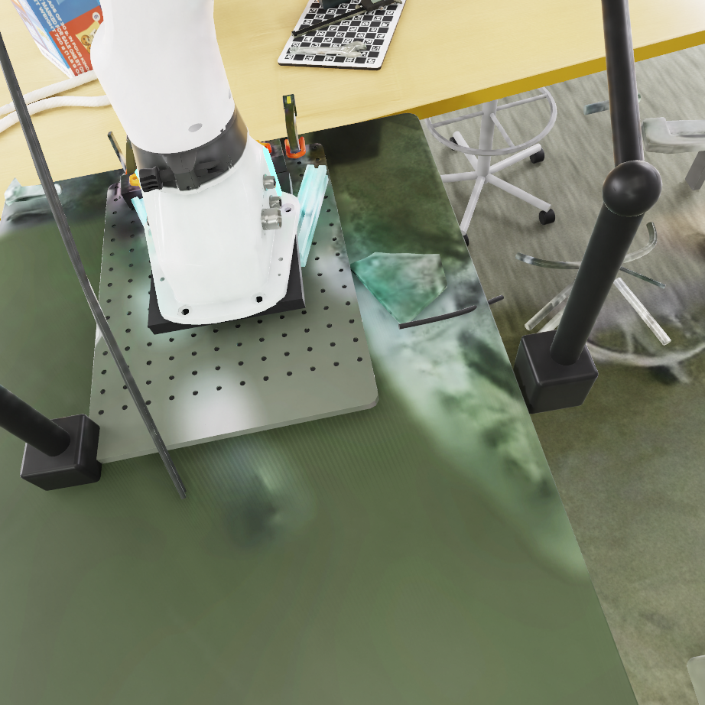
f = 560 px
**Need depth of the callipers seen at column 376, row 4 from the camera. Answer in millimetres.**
About 1116 mm.

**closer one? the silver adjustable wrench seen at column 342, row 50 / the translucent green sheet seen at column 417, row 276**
The translucent green sheet.

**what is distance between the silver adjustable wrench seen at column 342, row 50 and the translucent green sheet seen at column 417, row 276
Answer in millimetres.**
About 628 mm.

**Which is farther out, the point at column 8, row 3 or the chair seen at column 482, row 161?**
The chair seen at column 482, row 161.

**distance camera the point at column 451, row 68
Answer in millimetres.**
About 1012 mm.

